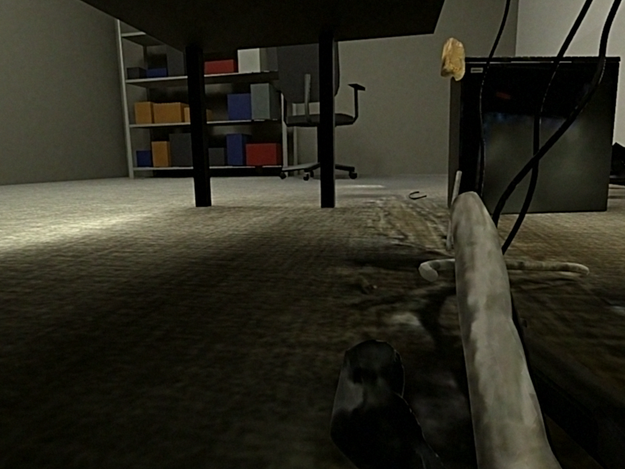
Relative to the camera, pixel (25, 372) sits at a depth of 27.8 cm.
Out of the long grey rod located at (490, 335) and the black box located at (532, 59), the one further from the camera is the black box.
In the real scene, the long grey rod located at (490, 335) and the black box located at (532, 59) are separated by 101.1 cm, point to point.
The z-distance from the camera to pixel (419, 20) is 103.8 cm.
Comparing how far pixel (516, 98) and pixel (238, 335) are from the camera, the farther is pixel (516, 98).
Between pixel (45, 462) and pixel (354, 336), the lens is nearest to pixel (45, 462).
